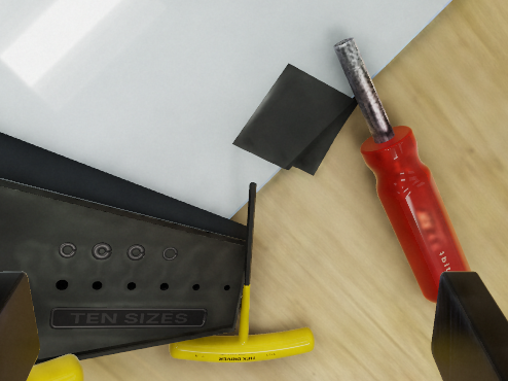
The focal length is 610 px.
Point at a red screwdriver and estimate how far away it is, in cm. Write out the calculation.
Pixel: (398, 146)
Endpoints: (376, 177), (420, 159)
Size in the image = √((420 − 376)² + (177 − 159)²) = 48 px
Actual size ≈ 2.4 cm
Distance = focal length × actual size ÷ size in the image = 610 × 2.4 ÷ 48 = 30.5 cm
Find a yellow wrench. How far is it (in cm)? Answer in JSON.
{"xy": [271, 346], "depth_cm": 34.0}
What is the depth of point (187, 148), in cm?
31.3
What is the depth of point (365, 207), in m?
0.339
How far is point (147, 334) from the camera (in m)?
0.316
